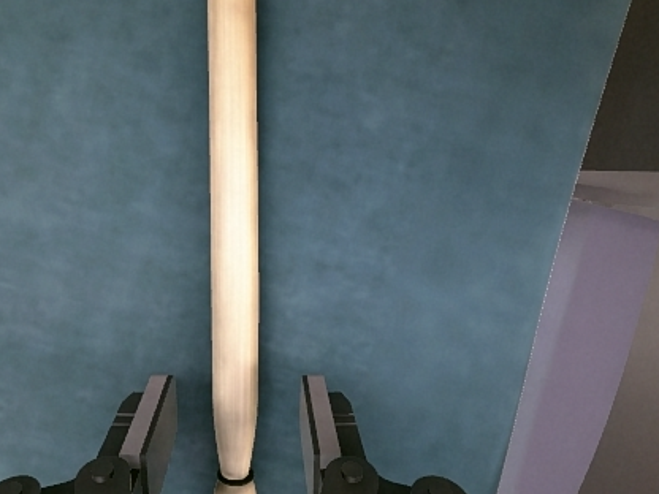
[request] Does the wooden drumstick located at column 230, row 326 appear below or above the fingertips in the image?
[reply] above
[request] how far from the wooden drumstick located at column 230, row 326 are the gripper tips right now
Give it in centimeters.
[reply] 2.5 cm
